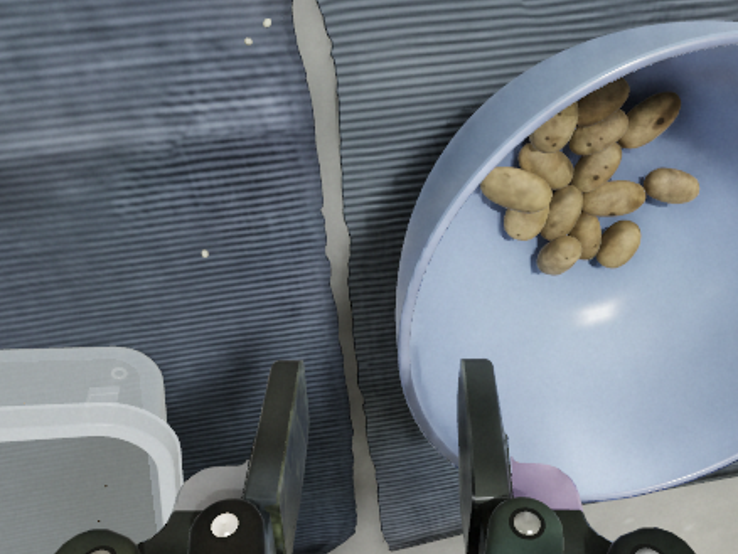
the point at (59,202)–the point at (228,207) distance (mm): 51
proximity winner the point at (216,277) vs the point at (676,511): point at (216,277)
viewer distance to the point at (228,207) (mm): 222
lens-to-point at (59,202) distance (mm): 213
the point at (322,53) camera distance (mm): 201
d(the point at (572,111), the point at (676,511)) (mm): 269
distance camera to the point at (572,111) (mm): 198
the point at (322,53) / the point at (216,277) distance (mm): 86
